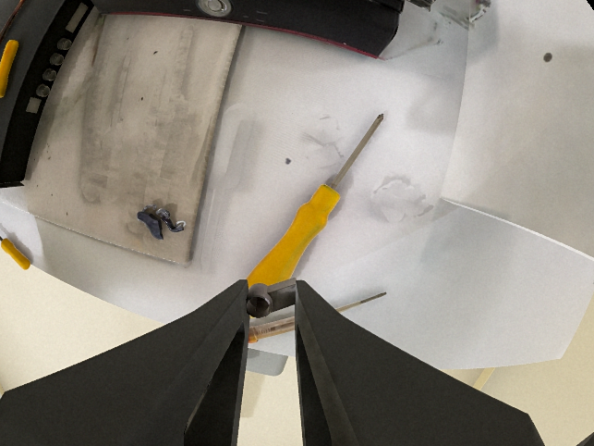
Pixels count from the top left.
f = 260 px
camera to the flat rectangular mat at [132, 99] distance pls
163 millimetres
Which is further into the scene, the spot at [74, 188] or the spot at [200, 341]?
the spot at [74, 188]
How far does the spot at [200, 341] sit from the yellow handled screwdriver at [26, 264]?
321 millimetres
distance camera the yellow handled screwdriver at [26, 264]
178 millimetres
camera to the large yellow screwdriver at [305, 225] distance pls
176 millimetres
